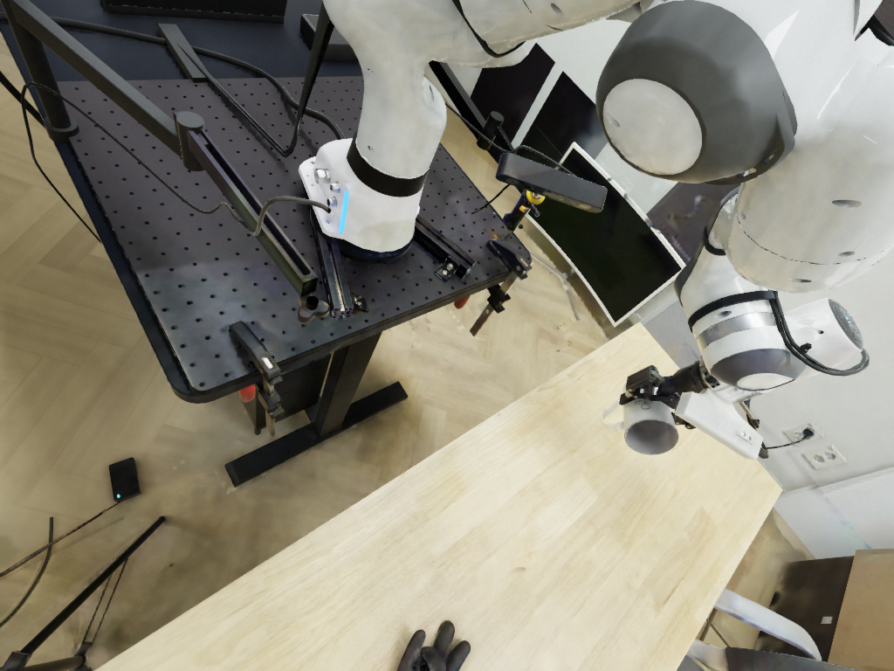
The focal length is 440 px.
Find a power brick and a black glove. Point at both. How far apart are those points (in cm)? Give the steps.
Power brick: pixel (121, 481), depth ≈ 111.6 cm
Black glove: pixel (435, 661), depth ≈ 58.8 cm
Difference across the image ≈ 82.0 cm
Depth difference = 111.6 - 58.8 = 52.8 cm
Total distance = √(difference across the image² + depth difference²) = √(82.0² + 52.8²) = 97.5 cm
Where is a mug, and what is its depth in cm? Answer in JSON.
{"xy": [653, 425], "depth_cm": 79.8}
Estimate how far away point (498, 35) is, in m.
0.380
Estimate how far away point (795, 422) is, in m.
1.829
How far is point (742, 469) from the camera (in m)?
1.024
